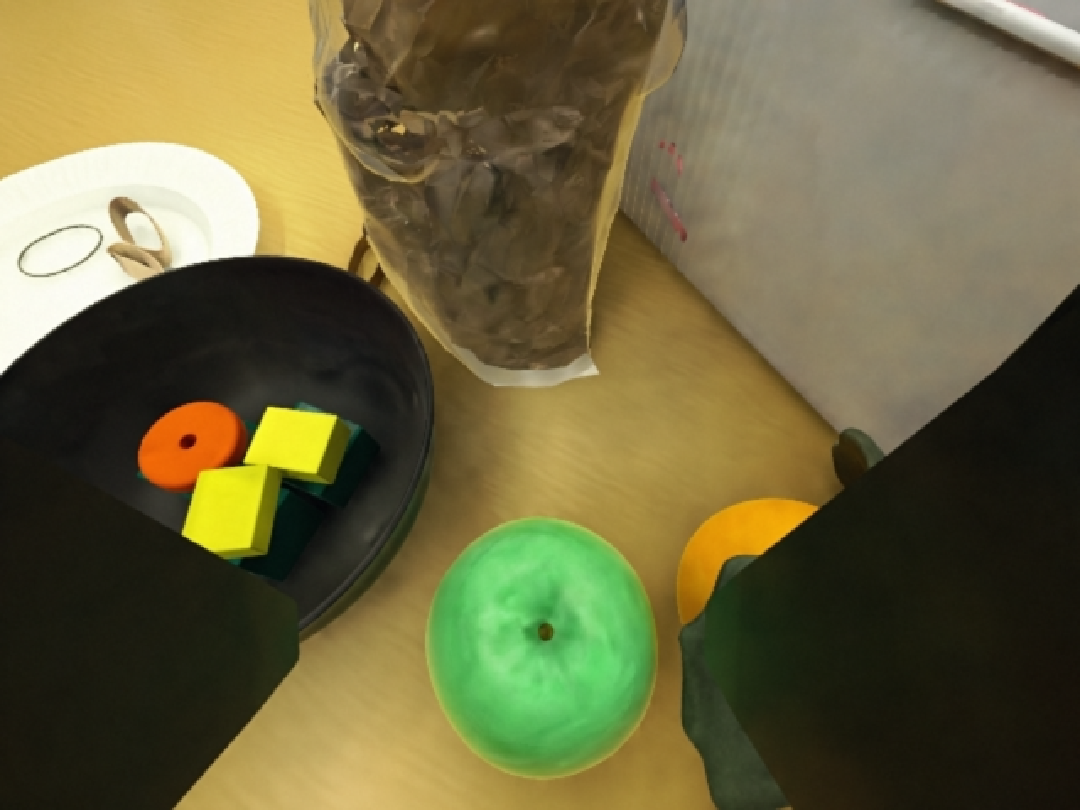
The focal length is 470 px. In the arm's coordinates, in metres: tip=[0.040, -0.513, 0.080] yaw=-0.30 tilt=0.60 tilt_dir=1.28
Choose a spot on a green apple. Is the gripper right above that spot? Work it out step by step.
Green apple: at (564, 606)
Where the gripper would land: (515, 637)
Offset right in the image ~ 0.014 m
Offset up in the image ~ 0.009 m
Image right, in the arm's axes = (cos(yaw), sin(yaw)) = (cos(-0.30), sin(-0.30)) = (0.955, -0.296)
Image up, in the arm's axes = (-sin(yaw), cos(yaw)) = (0.296, 0.955)
Move = offset right * image right + offset up * image up = 0.014 * (0.955, -0.296) + 0.009 * (0.296, 0.955) = (0.016, 0.004) m
New position = tip + move = (0.040, -0.513) + (0.016, 0.004) = (0.056, -0.509) m
Length of the move = sqrt(0.016**2 + 0.004**2) = 0.016 m
Lined up (within 0.02 m)? 0.016 < 0.02, so yes
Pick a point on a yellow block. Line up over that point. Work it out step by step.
Yellow block: at (242, 498)
Where the gripper would land: (515, 637)
Offset right in the image ~ -0.102 m
Offset up in the image ~ 0.047 m
Image right, in the arm's axes = (cos(yaw), sin(yaw)) = (cos(-0.30), sin(-0.30)) = (0.955, -0.296)
Image up, in the arm's axes = (-sin(yaw), cos(yaw)) = (0.296, 0.955)
Move = offset right * image right + offset up * image up = -0.102 * (0.955, -0.296) + 0.047 * (0.296, 0.955) = (-0.083, 0.075) m
New position = tip + move = (0.040, -0.513) + (-0.083, 0.075) = (-0.043, -0.438) m
Length of the move = sqrt((-0.083)**2 + 0.075**2) = 0.112 m
Lined up already (within 0.02 m)? 0.112 >= 0.02, so no
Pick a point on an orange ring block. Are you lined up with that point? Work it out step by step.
Orange ring block: at (176, 466)
Where the gripper would land: (515, 637)
Offset right in the image ~ -0.138 m
Offset up in the image ~ 0.062 m
Image right, in the arm's axes = (cos(yaw), sin(yaw)) = (cos(-0.30), sin(-0.30)) = (0.955, -0.296)
Image up, in the arm's axes = (-sin(yaw), cos(yaw)) = (0.296, 0.955)
Move = offset right * image right + offset up * image up = -0.138 * (0.955, -0.296) + 0.062 * (0.296, 0.955) = (-0.113, 0.100) m
New position = tip + move = (0.040, -0.513) + (-0.113, 0.100) = (-0.073, -0.413) m
Length of the move = sqrt((-0.113)**2 + 0.100**2) = 0.151 m
Lined up (within 0.02 m)? 0.151 >= 0.02, so no
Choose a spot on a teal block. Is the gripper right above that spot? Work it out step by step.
Teal block: at (351, 458)
Where the gripper would land: (515, 637)
Offset right in the image ~ -0.077 m
Offset up in the image ~ 0.073 m
Image right, in the arm's axes = (cos(yaw), sin(yaw)) = (cos(-0.30), sin(-0.30)) = (0.955, -0.296)
Image up, in the arm's axes = (-sin(yaw), cos(yaw)) = (0.296, 0.955)
Move = offset right * image right + offset up * image up = -0.077 * (0.955, -0.296) + 0.073 * (0.296, 0.955) = (-0.052, 0.093) m
New position = tip + move = (0.040, -0.513) + (-0.052, 0.093) = (-0.012, -0.420) m
Length of the move = sqrt((-0.052)**2 + 0.093**2) = 0.107 m
Lined up (within 0.02 m)? 0.107 >= 0.02, so no
